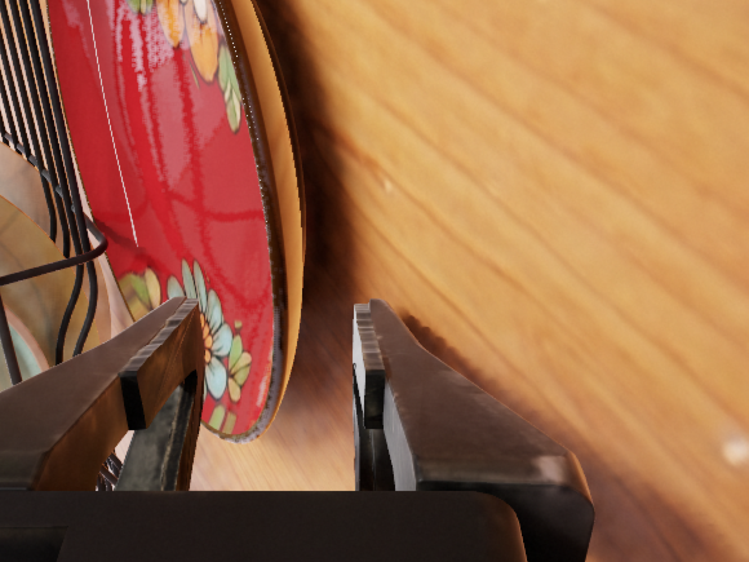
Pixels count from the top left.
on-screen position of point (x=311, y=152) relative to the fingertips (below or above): Above
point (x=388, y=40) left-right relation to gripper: Right
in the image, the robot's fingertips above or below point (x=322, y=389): Above
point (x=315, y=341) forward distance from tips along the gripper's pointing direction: 3.1 centimeters
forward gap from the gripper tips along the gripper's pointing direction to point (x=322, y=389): 2.8 centimeters
